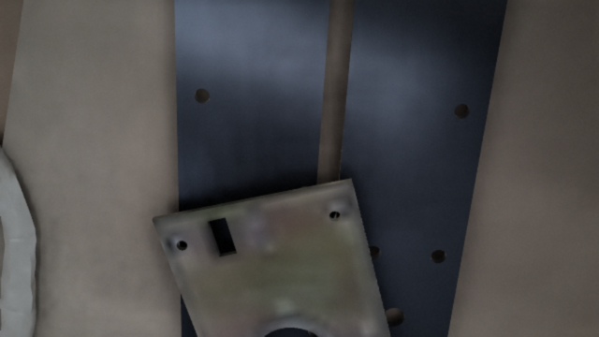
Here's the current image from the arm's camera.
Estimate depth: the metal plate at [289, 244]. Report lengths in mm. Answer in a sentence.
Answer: The metal plate at [289, 244] appears at a camera distance of 149 mm.
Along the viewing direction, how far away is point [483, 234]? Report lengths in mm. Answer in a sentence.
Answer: The z-distance from the camera to point [483, 234] is 157 mm.
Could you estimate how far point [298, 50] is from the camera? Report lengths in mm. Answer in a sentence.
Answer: Point [298, 50] sits 136 mm from the camera.
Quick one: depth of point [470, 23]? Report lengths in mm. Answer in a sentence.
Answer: The z-distance from the camera to point [470, 23] is 133 mm.
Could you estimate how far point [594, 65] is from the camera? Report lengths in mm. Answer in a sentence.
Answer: Point [594, 65] lies at roughly 141 mm from the camera.
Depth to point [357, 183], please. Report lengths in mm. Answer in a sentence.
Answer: The estimated depth of point [357, 183] from the camera is 148 mm.
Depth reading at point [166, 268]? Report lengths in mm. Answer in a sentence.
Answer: The estimated depth of point [166, 268] from the camera is 163 mm.
